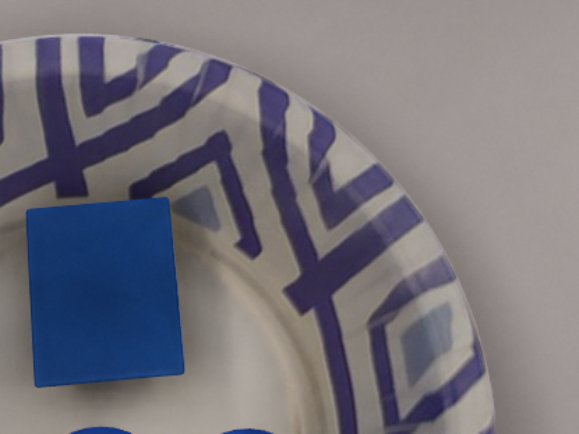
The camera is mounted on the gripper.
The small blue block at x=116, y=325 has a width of 3 centimetres.
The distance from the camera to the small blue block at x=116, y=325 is 20 centimetres.
